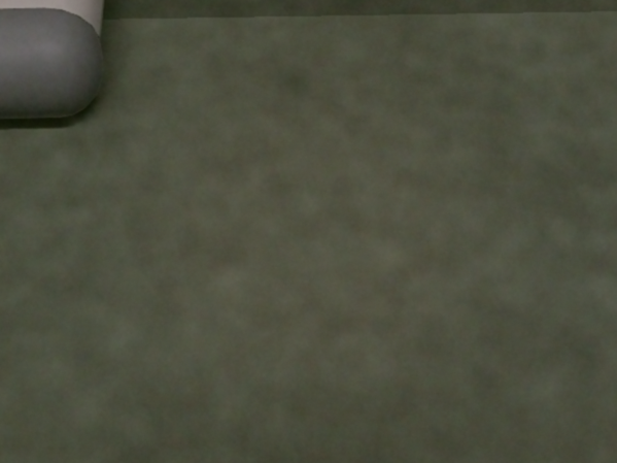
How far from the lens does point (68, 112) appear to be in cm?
32.2

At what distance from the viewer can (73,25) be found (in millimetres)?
312

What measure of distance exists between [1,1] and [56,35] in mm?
25

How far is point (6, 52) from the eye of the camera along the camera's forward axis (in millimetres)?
304

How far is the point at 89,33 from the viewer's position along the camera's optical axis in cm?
31.7

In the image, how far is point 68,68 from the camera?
30.8 centimetres

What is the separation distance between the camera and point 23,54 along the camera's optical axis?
0.304 metres

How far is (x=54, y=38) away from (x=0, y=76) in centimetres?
2.1

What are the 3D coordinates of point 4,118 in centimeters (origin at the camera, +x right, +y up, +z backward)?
(-10.5, 3.9, -32.3)

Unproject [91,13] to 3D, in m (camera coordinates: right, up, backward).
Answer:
(-0.075, 0.075, -0.322)

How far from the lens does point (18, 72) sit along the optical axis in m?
0.306

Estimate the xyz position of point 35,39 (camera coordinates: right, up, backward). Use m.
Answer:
(-0.089, 0.062, -0.305)

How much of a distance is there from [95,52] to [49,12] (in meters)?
0.019

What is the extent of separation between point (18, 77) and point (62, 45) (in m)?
0.018

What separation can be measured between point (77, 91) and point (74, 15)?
0.083ft

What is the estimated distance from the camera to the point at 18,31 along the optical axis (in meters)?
0.306

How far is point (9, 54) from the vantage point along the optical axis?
0.304 metres
